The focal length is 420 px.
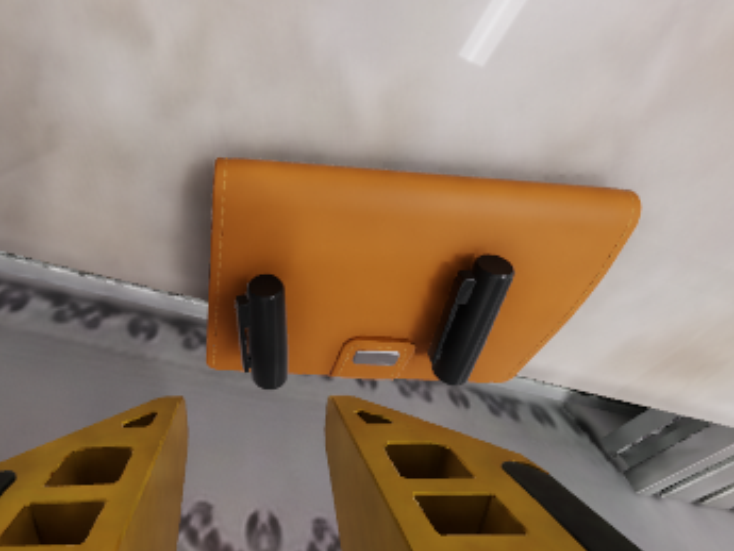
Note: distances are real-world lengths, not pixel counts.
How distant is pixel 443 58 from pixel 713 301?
13.6cm

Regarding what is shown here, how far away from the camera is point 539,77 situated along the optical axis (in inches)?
4.20

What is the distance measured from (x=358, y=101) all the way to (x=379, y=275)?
4.5cm

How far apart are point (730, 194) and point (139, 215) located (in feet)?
0.54

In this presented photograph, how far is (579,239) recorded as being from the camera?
12.5 cm

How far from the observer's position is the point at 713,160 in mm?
136

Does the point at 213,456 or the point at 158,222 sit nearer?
the point at 158,222

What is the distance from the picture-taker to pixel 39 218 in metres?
0.10

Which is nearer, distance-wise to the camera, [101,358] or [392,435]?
[392,435]

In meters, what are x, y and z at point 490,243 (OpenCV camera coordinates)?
(0.028, -0.009, 0.119)

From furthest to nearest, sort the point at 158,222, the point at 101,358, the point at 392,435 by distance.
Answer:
the point at 101,358
the point at 158,222
the point at 392,435

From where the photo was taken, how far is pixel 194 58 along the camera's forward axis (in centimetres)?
8.1

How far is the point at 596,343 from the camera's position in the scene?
18.5cm

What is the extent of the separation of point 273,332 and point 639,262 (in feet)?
0.39

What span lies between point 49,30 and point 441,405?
0.24m

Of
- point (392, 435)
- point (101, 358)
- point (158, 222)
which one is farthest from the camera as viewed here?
point (101, 358)

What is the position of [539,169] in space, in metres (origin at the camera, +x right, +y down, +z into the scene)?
(0.042, -0.029, 0.125)

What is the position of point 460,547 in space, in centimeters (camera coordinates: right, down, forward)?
(0.9, 2.9, 5.4)

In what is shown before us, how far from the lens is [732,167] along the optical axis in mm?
139

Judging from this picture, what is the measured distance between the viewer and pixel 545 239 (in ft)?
0.40

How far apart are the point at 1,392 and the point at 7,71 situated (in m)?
0.12

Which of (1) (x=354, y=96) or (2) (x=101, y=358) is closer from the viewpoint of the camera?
(1) (x=354, y=96)

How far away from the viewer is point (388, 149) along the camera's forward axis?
10.9 cm
